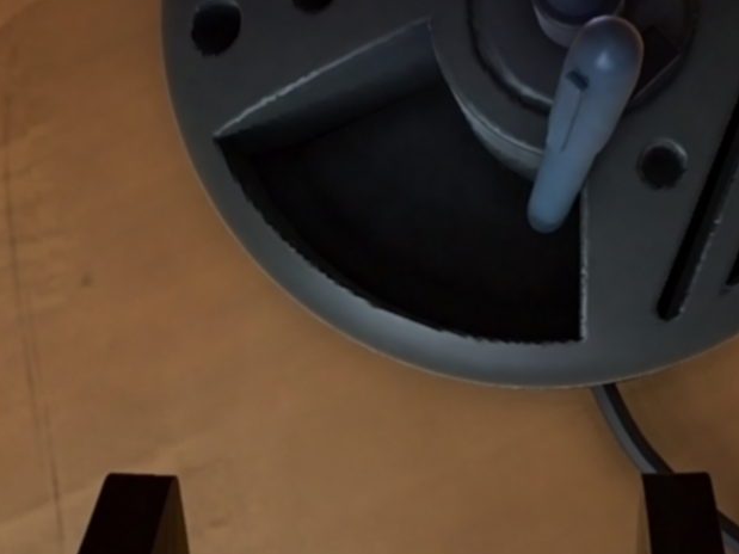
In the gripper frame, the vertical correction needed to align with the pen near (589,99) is 22 mm up.
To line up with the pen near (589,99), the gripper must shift right.
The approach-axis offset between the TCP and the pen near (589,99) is 54 mm.
